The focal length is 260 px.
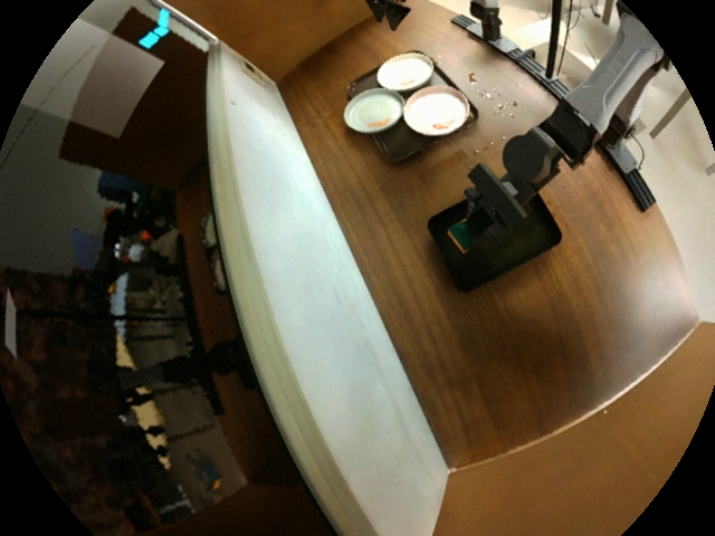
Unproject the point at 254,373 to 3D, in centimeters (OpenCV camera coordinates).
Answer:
(-12.8, 13.1, 28.6)

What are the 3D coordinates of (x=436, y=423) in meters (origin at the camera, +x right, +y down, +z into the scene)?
(0.192, 0.379, 0.532)

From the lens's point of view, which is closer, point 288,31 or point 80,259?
point 80,259

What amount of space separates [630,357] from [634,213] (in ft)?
1.13

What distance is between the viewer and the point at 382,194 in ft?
2.17

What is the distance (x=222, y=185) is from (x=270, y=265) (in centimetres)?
17.6

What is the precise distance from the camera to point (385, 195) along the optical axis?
657 millimetres

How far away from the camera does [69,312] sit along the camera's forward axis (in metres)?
0.12

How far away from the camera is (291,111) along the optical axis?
872mm

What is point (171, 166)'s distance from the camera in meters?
0.31

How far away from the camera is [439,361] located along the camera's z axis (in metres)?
0.55

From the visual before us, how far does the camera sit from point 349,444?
11.68 inches

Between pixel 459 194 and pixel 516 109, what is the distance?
31.4 cm

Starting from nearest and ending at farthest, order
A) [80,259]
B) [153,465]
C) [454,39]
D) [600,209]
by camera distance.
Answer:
[153,465] → [80,259] → [600,209] → [454,39]

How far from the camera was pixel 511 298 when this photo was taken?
49.8 centimetres

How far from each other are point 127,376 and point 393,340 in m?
0.55

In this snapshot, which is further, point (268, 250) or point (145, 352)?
point (268, 250)
